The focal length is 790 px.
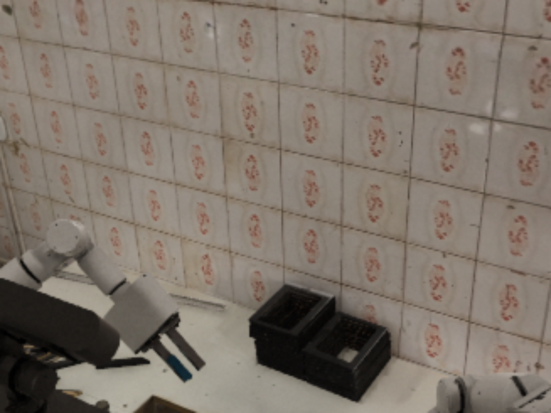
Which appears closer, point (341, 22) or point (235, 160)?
point (341, 22)

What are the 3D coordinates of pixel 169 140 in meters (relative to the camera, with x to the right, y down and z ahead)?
(-0.252, -0.155, 1.890)

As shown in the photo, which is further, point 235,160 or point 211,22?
point 235,160

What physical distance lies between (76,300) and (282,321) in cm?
58.3

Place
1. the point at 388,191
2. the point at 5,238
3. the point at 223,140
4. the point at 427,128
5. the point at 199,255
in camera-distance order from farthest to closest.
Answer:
1. the point at 5,238
2. the point at 199,255
3. the point at 223,140
4. the point at 388,191
5. the point at 427,128

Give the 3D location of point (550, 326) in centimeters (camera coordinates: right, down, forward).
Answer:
(54.6, 23.8, 156.0)

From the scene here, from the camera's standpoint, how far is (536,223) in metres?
1.49

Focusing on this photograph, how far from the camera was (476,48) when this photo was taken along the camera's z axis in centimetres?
140.9

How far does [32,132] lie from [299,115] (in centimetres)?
84.5

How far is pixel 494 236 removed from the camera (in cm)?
154.3

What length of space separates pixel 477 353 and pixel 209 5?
926 mm

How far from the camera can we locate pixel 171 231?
6.630ft

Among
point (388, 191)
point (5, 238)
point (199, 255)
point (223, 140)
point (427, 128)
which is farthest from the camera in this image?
point (5, 238)

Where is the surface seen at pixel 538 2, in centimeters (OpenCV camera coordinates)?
(43.3, -33.5, 132.3)

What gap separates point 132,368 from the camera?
70.56 inches

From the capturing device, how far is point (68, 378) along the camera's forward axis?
1.77m

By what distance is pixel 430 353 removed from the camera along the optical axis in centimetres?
174.6

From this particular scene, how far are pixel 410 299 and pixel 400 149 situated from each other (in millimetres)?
348

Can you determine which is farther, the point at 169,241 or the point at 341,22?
the point at 169,241

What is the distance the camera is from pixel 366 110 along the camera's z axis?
157.6 cm

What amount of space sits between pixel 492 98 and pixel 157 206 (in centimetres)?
91.9

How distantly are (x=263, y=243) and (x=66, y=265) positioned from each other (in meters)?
0.74

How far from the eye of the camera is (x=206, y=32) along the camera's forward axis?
5.582ft
